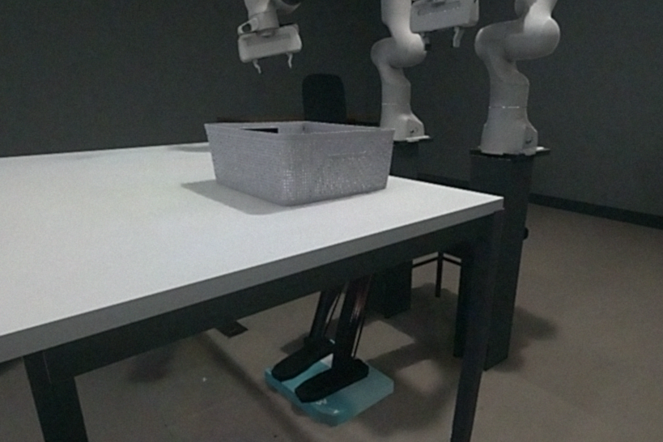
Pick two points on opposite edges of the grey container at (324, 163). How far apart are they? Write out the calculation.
True size ≈ 38.5 cm
Edges: (213, 166), (390, 162)
Size in the image = √((390 − 213)² + (166 − 162)²) = 177 px
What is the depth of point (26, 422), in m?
1.338
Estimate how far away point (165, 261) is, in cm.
53.6
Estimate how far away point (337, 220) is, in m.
0.707
